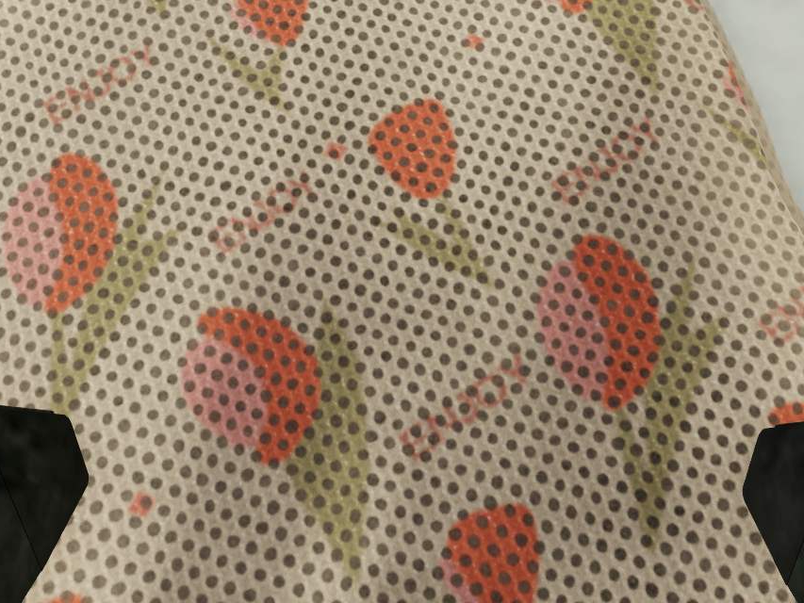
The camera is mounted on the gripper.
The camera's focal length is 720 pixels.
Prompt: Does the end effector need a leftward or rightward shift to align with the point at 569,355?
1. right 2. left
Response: 1.

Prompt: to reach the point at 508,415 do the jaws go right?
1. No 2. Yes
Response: 2.

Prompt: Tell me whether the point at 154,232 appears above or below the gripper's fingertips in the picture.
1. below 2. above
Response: 2.

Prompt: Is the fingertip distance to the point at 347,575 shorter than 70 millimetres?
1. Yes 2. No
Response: 1.

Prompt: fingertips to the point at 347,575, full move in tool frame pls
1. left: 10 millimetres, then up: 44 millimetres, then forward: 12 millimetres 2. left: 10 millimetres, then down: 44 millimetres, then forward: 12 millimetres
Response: 2.

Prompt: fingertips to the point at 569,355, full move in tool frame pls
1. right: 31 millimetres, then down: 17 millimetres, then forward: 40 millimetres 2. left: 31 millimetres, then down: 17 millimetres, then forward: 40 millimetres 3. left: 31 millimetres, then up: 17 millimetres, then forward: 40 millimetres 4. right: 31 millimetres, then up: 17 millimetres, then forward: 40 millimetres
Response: 1.

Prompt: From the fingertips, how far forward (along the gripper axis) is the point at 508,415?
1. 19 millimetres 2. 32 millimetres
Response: 2.

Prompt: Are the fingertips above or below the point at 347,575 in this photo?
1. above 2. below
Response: 1.

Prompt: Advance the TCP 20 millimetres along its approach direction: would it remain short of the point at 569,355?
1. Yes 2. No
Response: 1.

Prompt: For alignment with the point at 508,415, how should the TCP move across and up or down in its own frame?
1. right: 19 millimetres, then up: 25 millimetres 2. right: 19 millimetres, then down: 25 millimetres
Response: 2.

